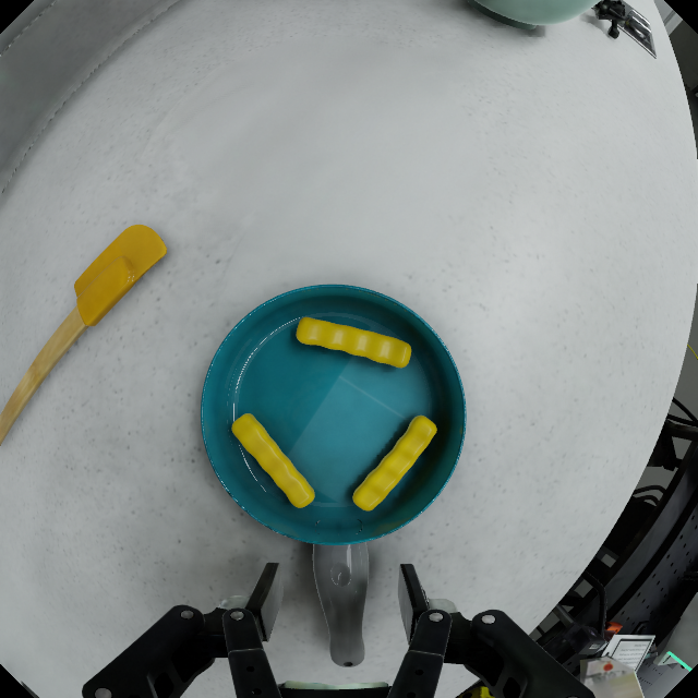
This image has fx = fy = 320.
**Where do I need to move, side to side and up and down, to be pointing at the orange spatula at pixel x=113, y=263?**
Approximately 0.133 meters to the left and 0.161 meters up.

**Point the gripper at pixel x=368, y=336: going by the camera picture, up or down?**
Head up to aim at pixel x=368, y=336.

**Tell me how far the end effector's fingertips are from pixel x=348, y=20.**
Roughly 0.386 meters.

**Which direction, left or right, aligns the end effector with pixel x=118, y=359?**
Easy: left.

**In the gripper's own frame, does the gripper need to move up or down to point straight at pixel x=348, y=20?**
In the gripper's frame, the vertical direction toward pixel x=348, y=20 is up.

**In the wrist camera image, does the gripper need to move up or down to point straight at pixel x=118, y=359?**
Nudge it up.

